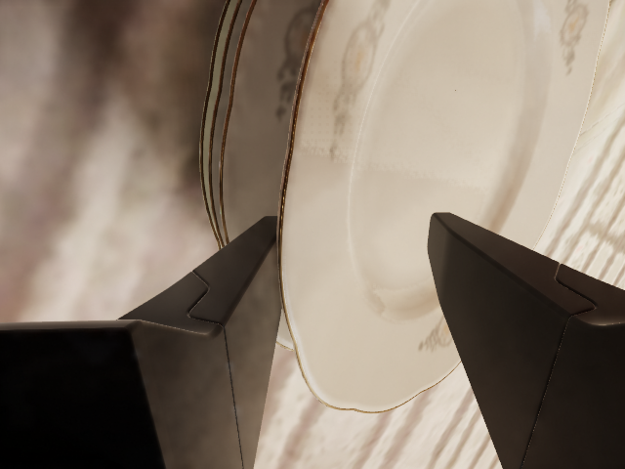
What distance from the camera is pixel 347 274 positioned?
0.126 meters

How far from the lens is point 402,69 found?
126 mm

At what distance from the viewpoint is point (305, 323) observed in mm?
109

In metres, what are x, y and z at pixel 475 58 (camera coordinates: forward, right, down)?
(0.151, 0.052, -0.057)

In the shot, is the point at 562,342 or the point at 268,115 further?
the point at 268,115

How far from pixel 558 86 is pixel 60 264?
7.63 inches

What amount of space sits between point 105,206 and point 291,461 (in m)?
0.183

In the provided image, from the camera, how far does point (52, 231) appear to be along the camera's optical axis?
0.136 metres

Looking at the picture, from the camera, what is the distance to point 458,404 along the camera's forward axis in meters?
0.364

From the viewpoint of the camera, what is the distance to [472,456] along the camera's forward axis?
0.431 meters

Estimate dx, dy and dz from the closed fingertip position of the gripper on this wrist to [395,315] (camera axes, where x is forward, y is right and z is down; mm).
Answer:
(48, 18, 27)

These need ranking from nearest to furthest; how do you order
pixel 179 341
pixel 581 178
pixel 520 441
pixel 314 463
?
pixel 179 341 < pixel 520 441 < pixel 314 463 < pixel 581 178

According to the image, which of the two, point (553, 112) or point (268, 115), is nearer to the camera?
point (268, 115)

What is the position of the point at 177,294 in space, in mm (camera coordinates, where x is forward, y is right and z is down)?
(68, -20, 9)

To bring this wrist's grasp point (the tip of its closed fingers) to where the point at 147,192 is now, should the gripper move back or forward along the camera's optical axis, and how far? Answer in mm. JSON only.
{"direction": "forward", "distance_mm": 37}

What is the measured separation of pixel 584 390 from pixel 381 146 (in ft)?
0.282

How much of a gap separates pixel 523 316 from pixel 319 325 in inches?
2.23

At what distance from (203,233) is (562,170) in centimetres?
16.3

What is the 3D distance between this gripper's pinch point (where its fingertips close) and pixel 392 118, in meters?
0.039

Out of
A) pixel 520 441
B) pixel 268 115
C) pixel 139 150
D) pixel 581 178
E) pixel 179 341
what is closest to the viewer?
pixel 179 341

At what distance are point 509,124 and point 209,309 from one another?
0.164m

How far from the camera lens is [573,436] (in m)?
0.061

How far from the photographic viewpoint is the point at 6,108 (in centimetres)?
11.8

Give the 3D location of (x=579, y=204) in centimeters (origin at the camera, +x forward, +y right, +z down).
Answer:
(35.0, 19.9, -2.2)

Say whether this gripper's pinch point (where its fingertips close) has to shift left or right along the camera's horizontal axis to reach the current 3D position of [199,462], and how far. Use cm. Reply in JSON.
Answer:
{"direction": "left", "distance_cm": 2.3}

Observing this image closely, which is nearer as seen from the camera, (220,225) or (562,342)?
(562,342)

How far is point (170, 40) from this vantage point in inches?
5.30
